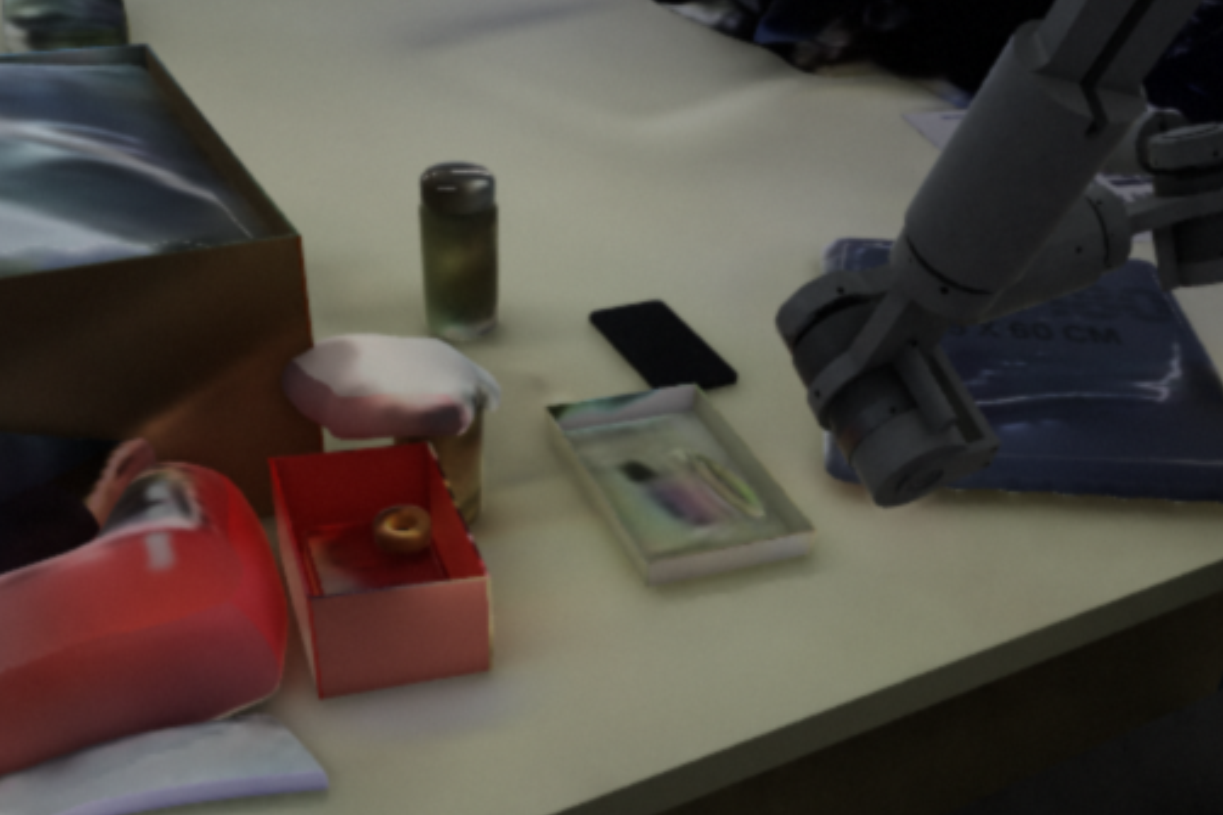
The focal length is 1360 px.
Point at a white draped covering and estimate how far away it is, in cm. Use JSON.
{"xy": [412, 400], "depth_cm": 97.0}
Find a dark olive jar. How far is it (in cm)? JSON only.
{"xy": [463, 261], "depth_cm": 126.5}
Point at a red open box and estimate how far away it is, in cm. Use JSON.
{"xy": [436, 633], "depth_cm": 90.7}
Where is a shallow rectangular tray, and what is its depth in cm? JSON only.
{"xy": [647, 526], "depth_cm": 108.9}
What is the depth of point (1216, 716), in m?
1.51
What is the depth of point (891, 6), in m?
2.00
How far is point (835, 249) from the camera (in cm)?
149.2
